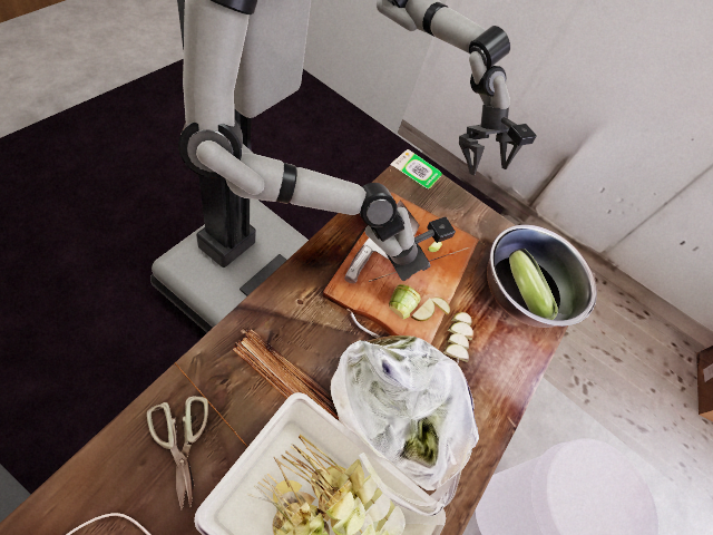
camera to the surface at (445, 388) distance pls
Around 0.876 meters

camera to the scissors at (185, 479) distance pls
Around 0.776 meters

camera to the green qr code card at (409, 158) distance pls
Around 1.279 meters

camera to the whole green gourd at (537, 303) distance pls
Around 1.054 meters

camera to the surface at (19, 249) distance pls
Around 1.683 meters

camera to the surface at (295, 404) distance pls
Around 0.766 meters

